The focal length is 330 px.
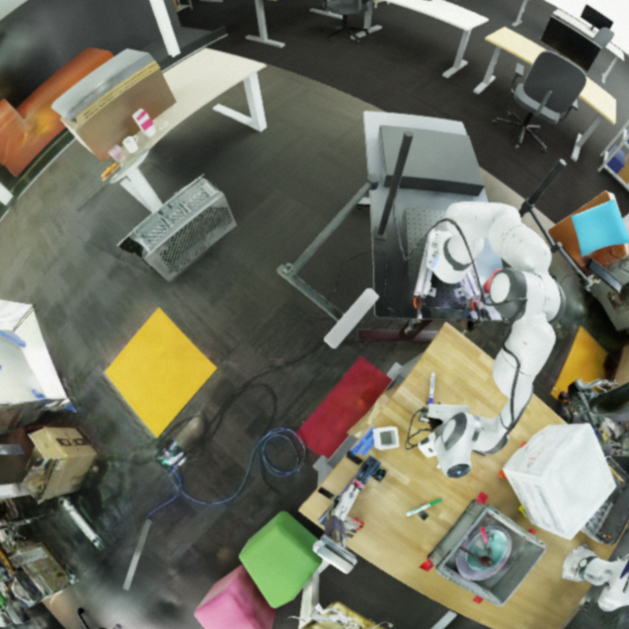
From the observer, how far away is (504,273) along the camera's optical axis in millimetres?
632

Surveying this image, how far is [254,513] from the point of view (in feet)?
5.466

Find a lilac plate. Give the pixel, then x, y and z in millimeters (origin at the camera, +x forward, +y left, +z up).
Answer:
(460, 564), at (910, -556, -950)

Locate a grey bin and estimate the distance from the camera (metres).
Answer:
[513,567], 0.862 metres

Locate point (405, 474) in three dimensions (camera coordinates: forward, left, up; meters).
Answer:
(1.046, -0.323, -0.570)

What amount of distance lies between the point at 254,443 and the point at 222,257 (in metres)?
1.236

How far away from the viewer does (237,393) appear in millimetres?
1890

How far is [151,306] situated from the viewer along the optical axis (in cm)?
207.1

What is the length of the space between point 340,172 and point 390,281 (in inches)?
57.87

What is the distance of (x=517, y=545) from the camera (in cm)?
91.5

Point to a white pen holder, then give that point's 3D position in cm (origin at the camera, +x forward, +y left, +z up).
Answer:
(385, 441), at (107.7, -24.9, -44.7)

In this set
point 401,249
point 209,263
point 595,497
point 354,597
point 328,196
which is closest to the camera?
point 595,497

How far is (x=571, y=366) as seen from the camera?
1865 mm

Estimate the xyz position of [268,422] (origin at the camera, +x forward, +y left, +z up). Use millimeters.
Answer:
(1836, 271, -628)

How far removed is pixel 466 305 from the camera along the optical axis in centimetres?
121.6

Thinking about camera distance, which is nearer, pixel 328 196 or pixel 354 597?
pixel 354 597

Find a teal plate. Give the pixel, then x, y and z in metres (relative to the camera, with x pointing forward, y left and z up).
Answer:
(498, 537), at (0.930, -0.713, -0.867)

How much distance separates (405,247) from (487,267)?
378 mm

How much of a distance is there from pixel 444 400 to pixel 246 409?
46.33 inches

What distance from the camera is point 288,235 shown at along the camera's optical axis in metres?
2.203

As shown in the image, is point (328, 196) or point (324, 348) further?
point (328, 196)
